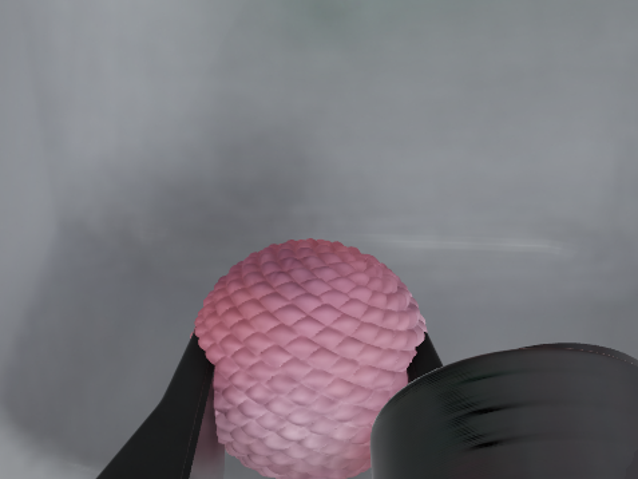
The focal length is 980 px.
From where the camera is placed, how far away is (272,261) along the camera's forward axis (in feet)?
0.513

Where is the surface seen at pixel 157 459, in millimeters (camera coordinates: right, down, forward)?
(-22, 30, 134)

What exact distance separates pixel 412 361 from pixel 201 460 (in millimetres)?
36

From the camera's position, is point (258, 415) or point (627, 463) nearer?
point (627, 463)

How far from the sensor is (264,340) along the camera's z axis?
14.8cm

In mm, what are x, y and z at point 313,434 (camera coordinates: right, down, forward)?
(-1, 30, 149)

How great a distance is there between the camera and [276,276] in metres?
0.153

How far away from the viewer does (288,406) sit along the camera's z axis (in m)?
0.147

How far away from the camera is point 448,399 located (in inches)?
2.53

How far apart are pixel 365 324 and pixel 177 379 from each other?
0.030m

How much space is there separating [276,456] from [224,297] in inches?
1.03

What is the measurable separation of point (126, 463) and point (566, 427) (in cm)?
8.6

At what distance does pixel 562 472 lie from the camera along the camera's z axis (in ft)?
0.189

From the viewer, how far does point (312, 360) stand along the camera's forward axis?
146mm

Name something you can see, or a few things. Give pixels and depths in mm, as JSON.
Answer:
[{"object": "pink ball", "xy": [290, 333], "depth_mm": 147}]

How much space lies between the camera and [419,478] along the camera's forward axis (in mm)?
62

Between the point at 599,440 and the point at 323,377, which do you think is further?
the point at 323,377

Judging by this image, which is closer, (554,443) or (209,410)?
(554,443)
